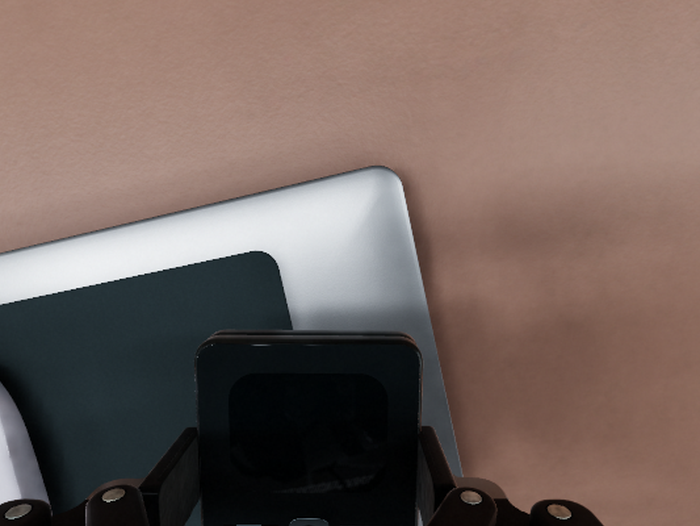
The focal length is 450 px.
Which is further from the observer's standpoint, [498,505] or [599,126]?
[599,126]

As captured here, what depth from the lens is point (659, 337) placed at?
0.715 ft

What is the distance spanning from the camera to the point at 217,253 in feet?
0.659

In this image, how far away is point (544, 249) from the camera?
215 mm

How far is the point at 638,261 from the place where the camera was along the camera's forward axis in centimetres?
21.5

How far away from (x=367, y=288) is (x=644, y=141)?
0.145m

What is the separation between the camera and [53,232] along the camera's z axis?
0.218 metres

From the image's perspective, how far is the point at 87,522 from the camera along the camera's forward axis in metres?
0.096

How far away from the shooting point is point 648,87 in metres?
0.209

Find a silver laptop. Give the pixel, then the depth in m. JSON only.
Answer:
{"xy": [352, 232], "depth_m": 0.199}

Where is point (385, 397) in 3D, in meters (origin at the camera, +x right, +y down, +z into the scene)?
(0.011, 0.042, 0.139)

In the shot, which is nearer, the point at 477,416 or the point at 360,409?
the point at 360,409

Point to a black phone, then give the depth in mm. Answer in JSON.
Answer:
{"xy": [317, 510], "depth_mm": 143}

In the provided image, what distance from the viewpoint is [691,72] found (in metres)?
0.208

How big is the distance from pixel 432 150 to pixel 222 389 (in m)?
0.141

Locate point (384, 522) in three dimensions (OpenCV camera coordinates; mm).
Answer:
(11, 85, 143)

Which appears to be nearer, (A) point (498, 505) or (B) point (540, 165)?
(A) point (498, 505)

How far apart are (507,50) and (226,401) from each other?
0.190 meters

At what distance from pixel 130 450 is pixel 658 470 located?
0.853 ft
